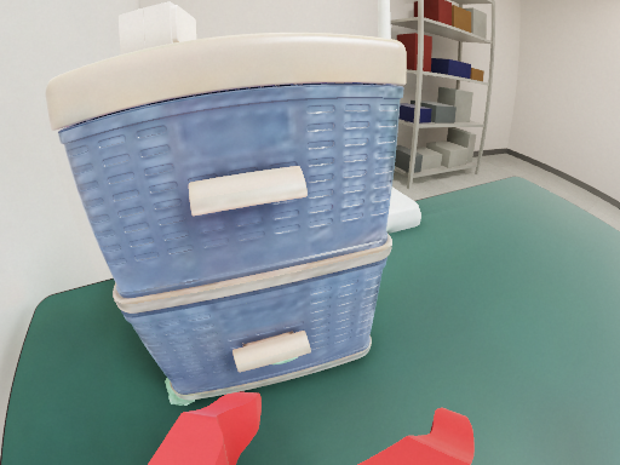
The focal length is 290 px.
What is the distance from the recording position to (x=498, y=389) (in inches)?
5.31

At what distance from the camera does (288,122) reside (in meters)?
0.087

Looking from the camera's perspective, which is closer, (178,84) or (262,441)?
(178,84)

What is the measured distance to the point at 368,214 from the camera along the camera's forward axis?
0.117 m

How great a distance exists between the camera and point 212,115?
7.8 centimetres

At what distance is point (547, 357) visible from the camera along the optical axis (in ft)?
0.474

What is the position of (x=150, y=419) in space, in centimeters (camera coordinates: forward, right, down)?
(12.5, -9.2, 10.8)

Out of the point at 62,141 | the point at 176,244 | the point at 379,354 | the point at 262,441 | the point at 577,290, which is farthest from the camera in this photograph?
the point at 577,290

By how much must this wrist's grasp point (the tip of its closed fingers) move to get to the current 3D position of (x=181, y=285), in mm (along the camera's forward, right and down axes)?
(28, -49, -31)

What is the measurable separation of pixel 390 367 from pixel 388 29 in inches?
12.86

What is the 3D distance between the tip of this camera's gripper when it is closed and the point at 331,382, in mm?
88

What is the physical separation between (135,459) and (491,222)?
1.314 ft

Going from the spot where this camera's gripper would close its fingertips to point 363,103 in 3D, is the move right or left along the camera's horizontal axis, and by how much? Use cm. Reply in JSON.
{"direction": "right", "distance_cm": 1.9}

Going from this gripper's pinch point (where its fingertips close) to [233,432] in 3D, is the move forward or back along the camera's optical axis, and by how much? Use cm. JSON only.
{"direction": "back", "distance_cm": 1.7}

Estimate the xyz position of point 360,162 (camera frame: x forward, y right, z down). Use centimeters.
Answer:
(10.3, 1.8, -2.5)

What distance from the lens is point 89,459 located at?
0.306 feet

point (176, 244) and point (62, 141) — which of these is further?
point (176, 244)

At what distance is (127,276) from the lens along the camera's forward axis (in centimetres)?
9.5

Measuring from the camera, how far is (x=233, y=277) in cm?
11.0

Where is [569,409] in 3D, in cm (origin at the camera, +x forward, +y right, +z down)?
(10.6, 16.6, 11.3)

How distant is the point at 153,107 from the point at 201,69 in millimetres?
18

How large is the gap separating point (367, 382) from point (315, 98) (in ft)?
0.493

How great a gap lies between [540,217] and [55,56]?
0.783 meters

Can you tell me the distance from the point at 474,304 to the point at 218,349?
0.188 metres

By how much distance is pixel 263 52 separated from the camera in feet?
0.239

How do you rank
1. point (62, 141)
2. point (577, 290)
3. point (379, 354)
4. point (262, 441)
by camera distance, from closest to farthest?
point (62, 141) < point (262, 441) < point (379, 354) < point (577, 290)

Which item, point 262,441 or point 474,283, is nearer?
point 262,441
